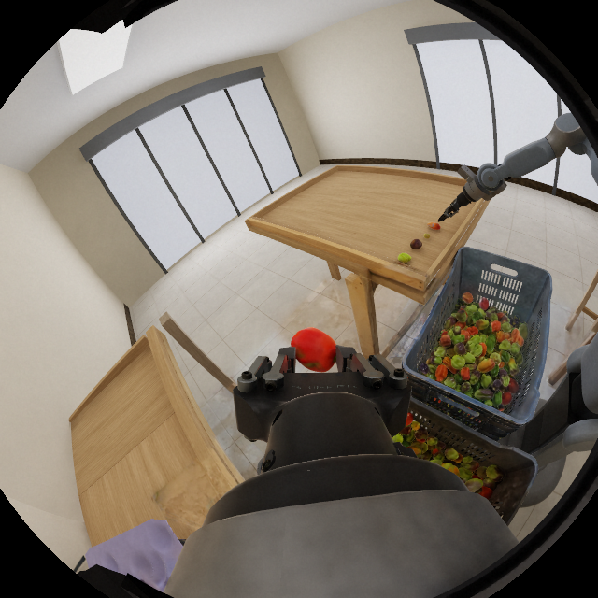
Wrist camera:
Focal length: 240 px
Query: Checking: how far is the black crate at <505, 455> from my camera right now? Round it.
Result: I'd say 34 cm.
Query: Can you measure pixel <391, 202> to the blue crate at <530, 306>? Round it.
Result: Roughly 85 cm in a straight line.
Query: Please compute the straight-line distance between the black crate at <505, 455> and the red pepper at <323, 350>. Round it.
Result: Around 57 cm.
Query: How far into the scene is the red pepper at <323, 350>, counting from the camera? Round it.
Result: That's 21 cm.
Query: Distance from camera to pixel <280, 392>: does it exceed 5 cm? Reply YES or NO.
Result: YES
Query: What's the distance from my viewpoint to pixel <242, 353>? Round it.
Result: Looks like 195 cm.
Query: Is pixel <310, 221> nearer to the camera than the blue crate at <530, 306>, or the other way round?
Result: the blue crate at <530, 306>
